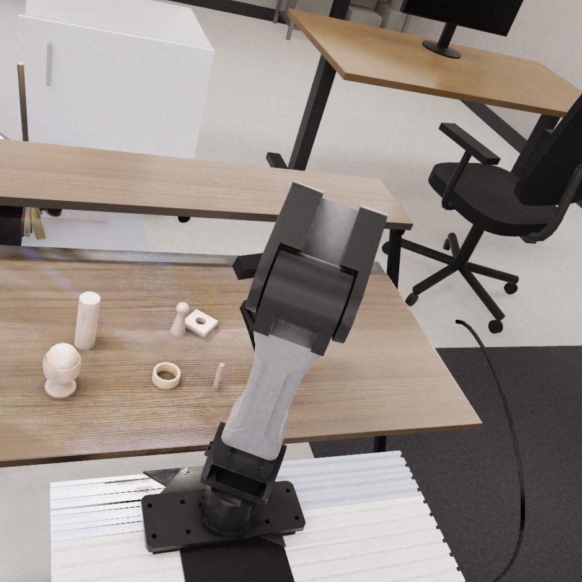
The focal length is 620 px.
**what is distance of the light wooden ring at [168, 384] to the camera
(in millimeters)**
904

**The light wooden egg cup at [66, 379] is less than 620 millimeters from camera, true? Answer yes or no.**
No

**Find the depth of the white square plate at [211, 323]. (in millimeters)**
1036

